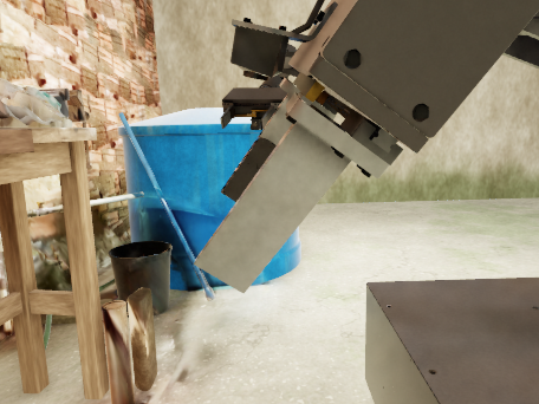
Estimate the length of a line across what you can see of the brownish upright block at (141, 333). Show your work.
Physical size ≈ 28.3 cm
Edge pixels: (138, 289), (147, 390)
Size in pixels = √((147 - 138)² + (390 - 289)²) = 101 px
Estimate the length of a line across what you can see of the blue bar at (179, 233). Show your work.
Physical size ≈ 89.5 cm
Edge pixels: (119, 113), (212, 299)
Size in pixels = √((212 - 119)² + (299 - 113)²) = 208 px
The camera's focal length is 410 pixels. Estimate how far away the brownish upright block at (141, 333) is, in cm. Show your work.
Distance = focal length × physical size / size in pixels = 410 × 28.3 / 101 = 114.9 cm
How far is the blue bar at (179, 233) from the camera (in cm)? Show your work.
Distance = focal length × physical size / size in pixels = 410 × 89.5 / 208 = 176.4 cm
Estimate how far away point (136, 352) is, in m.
1.125
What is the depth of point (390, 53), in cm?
11.8
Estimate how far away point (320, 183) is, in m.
0.156
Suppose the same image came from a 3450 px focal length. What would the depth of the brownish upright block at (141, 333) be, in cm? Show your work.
Distance = focal length × physical size / size in pixels = 3450 × 28.3 / 101 = 966.7 cm
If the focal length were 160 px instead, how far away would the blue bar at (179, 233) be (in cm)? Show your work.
Distance = focal length × physical size / size in pixels = 160 × 89.5 / 208 = 68.8 cm
